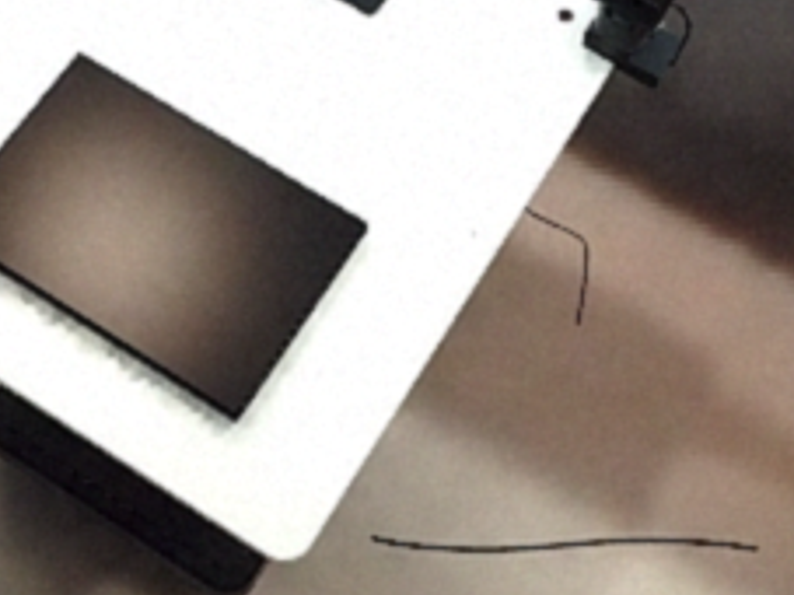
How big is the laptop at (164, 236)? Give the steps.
True size: about 38.1 cm
Opposite edges: (7, 136), (304, 325)
Size in the image = sqrt((304 - 7)^2 + (325 - 136)^2) = 352 px
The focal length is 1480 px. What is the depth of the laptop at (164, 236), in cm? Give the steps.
Distance from the camera = focal length * true size / size in the image = 1480 * 38.1 / 352 = 160.2 cm
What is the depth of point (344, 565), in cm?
219.9
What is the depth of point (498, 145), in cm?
164.2
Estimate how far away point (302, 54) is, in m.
1.680
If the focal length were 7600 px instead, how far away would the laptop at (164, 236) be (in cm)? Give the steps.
Distance from the camera = focal length * true size / size in the image = 7600 * 38.1 / 352 = 822.6 cm
